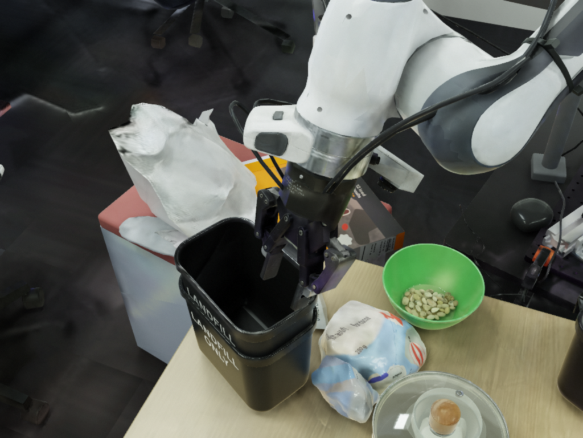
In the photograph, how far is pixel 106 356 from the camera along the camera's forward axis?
189.0cm

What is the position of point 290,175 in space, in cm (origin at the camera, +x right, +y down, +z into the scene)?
(-0.1, -4.4, 66.3)

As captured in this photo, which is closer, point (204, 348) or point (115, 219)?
point (204, 348)

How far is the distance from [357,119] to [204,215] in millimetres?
740

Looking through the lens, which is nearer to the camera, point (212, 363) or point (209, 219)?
point (212, 363)

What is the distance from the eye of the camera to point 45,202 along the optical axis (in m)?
2.35

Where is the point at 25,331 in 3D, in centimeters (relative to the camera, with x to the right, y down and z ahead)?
(-79.0, 33.3, 195.9)

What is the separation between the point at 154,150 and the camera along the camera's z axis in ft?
4.06

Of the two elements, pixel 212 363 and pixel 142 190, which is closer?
pixel 212 363

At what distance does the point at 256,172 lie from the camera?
1.53 meters

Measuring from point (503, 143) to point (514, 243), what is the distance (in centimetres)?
69.1

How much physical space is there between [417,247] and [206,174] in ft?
1.45

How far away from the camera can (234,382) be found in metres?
0.92

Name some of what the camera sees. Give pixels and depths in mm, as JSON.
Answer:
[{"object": "black bin", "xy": [257, 388], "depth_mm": 874}, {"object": "white bag", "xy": [192, 157], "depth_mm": 1285}, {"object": "green bowl", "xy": [467, 285], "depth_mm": 1056}]

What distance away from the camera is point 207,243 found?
0.92m

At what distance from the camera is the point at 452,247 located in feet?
3.93

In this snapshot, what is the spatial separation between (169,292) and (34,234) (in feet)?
2.98

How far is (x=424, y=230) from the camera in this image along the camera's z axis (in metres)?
2.23
